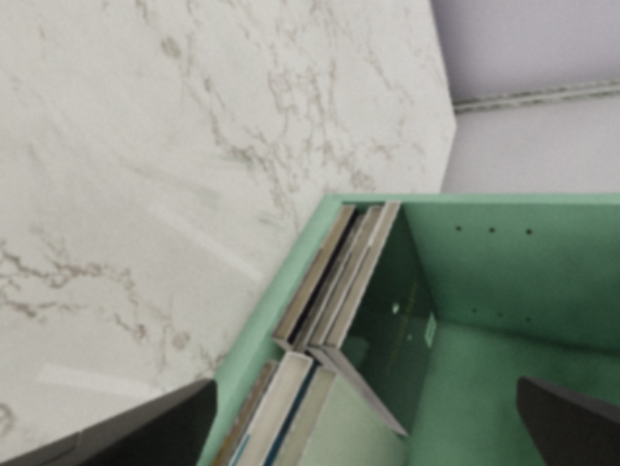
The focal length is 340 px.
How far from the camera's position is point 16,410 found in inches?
7.41

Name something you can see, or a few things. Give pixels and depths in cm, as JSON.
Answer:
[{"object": "dark green book", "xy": [405, 321], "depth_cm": 33.3}]

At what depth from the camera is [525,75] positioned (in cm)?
71.6

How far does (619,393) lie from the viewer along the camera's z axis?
30.9 centimetres

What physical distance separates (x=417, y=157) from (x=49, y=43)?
52.5 cm

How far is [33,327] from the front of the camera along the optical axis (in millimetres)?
192

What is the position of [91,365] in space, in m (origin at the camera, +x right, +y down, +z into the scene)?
(-0.119, 0.075, 0.212)

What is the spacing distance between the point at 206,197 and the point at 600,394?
432 millimetres

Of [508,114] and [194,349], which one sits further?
[508,114]

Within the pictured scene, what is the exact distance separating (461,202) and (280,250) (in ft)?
0.559

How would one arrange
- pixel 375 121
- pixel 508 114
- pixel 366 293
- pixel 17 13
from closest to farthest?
1. pixel 17 13
2. pixel 366 293
3. pixel 375 121
4. pixel 508 114

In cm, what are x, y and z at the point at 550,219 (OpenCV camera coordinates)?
(19.7, -1.1, 25.1)

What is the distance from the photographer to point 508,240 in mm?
287

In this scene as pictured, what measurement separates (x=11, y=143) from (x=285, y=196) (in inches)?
7.38

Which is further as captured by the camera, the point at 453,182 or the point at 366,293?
the point at 453,182

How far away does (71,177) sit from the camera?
0.662ft

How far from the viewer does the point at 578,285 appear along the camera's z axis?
0.286 m

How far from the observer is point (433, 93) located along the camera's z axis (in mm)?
650
